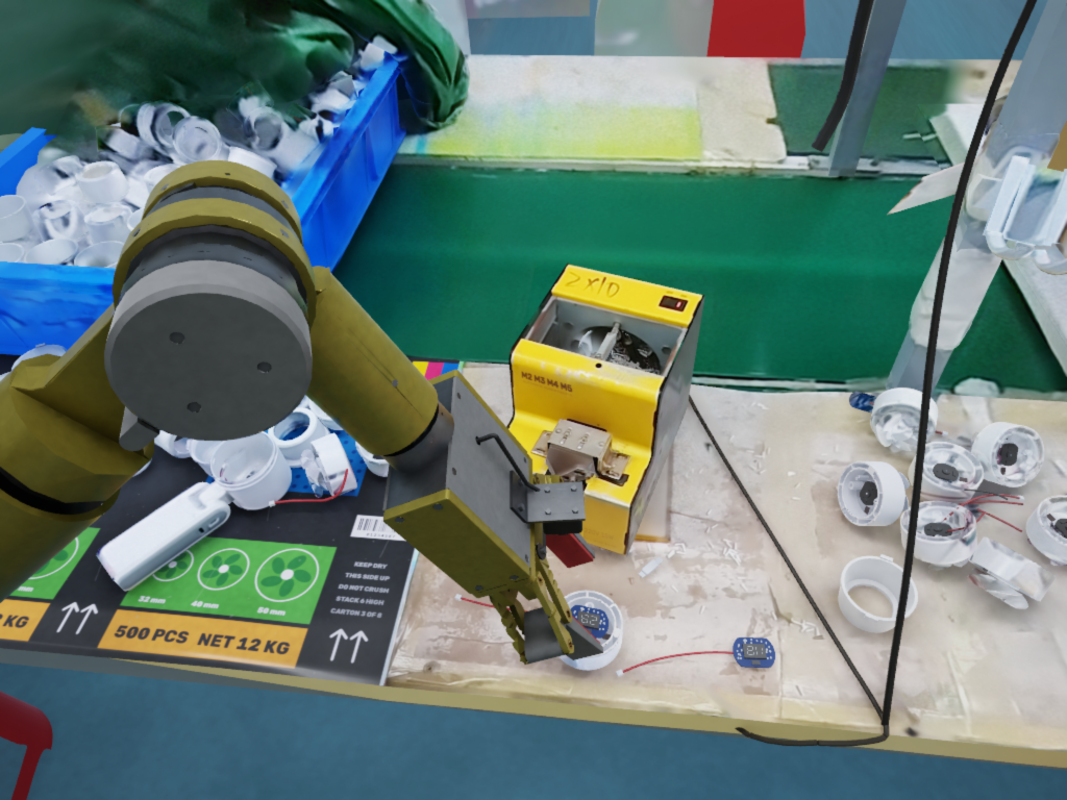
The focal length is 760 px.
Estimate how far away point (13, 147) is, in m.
0.909
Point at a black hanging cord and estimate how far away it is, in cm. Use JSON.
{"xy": [913, 520], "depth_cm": 50.6}
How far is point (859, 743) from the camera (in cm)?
52.3
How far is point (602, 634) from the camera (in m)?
0.555
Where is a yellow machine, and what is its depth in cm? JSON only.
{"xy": [622, 381], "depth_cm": 56.8}
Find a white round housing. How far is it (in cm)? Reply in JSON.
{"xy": [1011, 463], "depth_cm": 65.6}
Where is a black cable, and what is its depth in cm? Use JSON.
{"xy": [872, 700], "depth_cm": 54.1}
